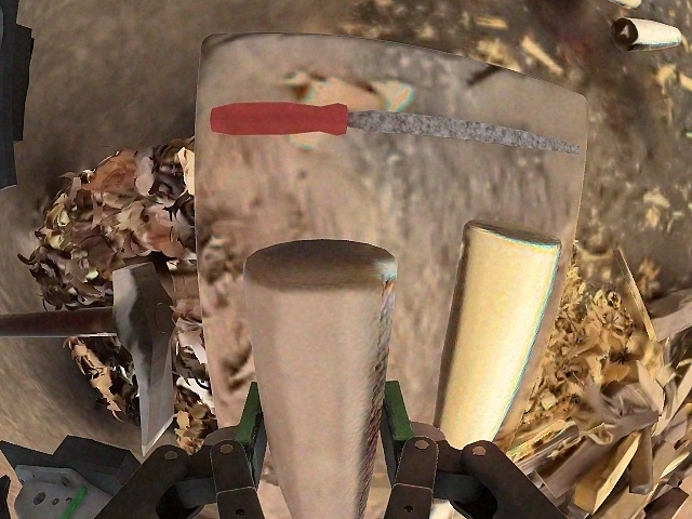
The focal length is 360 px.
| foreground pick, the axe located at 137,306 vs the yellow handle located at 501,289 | the yellow handle |
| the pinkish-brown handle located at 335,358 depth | 102 mm |
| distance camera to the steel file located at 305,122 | 148 mm |
